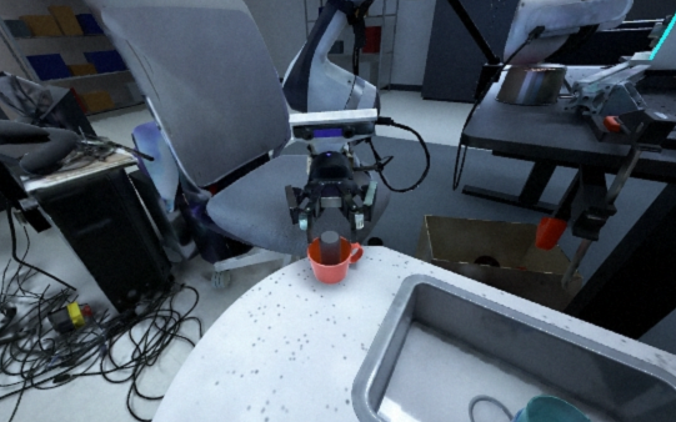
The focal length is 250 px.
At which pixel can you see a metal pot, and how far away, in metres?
(530, 91), 0.459 metres

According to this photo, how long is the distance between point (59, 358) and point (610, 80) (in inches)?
58.00

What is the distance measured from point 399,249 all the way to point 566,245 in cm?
72.1

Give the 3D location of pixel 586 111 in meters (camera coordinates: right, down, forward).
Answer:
(0.333, -0.136, 0.372)

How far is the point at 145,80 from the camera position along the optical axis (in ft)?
1.686

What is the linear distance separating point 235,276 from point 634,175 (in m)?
1.117

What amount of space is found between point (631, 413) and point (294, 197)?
415mm

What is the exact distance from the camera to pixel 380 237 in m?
1.233

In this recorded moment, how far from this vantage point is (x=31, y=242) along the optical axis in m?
1.204

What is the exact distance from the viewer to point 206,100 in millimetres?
663

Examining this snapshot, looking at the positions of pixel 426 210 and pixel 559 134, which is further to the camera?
pixel 426 210

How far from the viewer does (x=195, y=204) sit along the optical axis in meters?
0.713

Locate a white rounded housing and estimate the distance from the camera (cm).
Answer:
(534,20), 39.0 cm

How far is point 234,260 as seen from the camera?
943mm

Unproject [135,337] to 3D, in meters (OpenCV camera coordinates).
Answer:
(-0.707, 0.437, 0.821)

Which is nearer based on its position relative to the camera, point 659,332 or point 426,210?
point 659,332

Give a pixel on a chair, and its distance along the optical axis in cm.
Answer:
(200, 64), 64.6 cm

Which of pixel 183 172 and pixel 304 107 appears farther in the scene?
pixel 183 172

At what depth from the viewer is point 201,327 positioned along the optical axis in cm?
85.6

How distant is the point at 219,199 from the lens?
0.680 m
